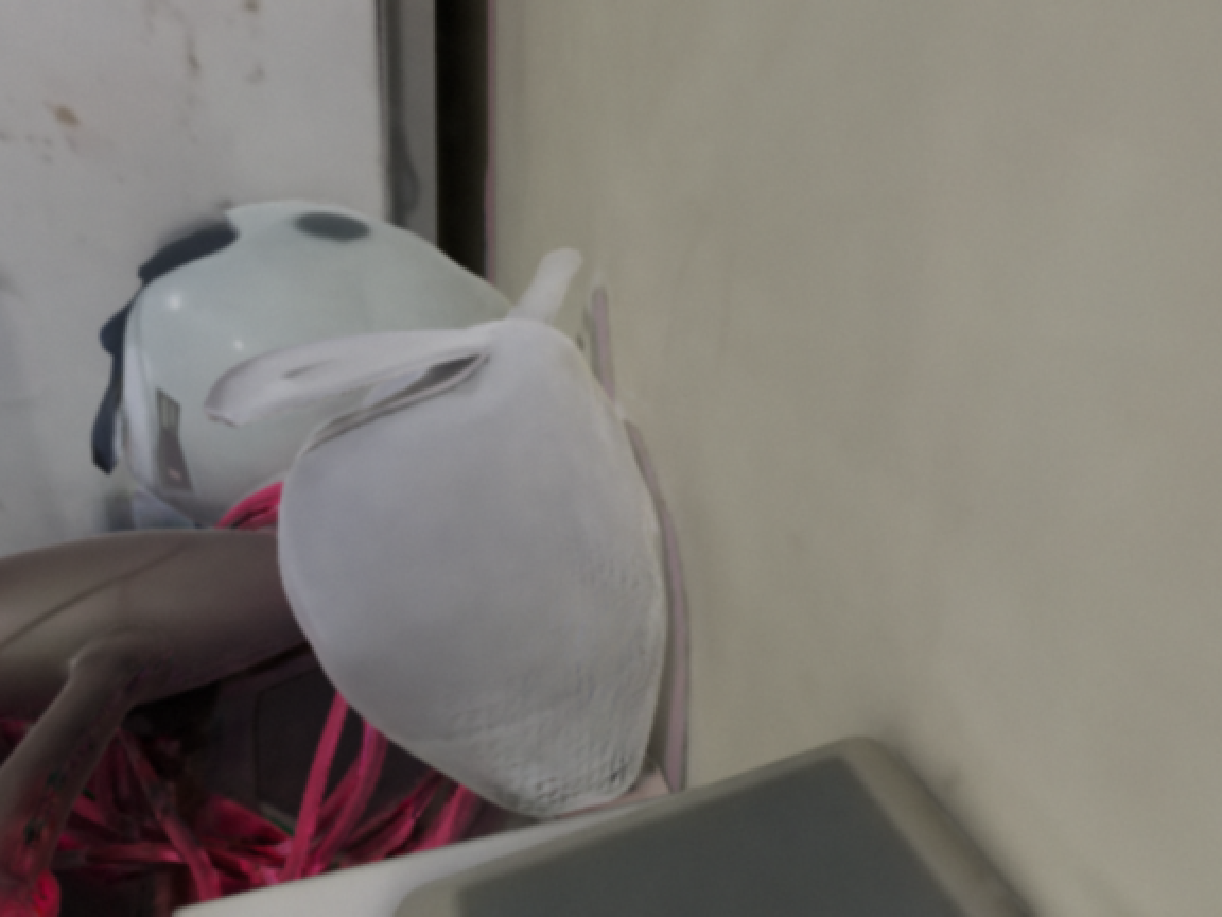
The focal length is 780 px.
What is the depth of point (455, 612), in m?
0.24
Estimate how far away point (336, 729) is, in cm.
30.4
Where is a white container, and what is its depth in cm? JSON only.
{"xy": [493, 453], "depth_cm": 26.7}
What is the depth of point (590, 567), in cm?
28.7
